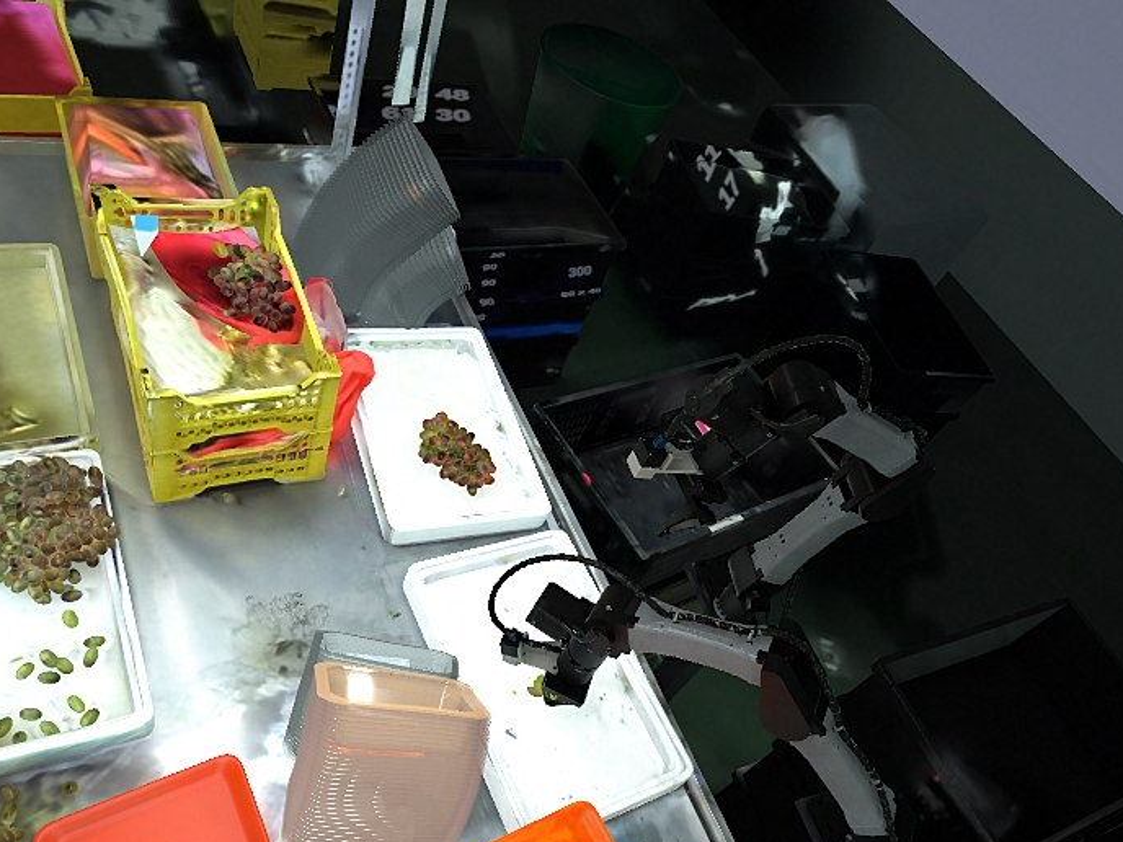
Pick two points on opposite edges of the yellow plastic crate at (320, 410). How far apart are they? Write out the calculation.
Real size ~ 28.8 cm
Opposite edges: (125, 328), (299, 283)
Size in pixels = sqrt((299 - 125)**2 + (328 - 283)**2) = 180 px
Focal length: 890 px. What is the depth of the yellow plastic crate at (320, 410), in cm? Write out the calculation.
Distance from the camera = focal length * real size / size in pixels = 890 * 28.8 / 180 = 142.4 cm
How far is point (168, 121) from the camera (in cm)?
177.3
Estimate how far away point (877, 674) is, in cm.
165.4
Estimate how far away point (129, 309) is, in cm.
133.8
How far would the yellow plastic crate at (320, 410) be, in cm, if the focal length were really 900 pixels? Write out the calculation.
Distance from the camera = focal length * real size / size in pixels = 900 * 28.8 / 180 = 144.0 cm
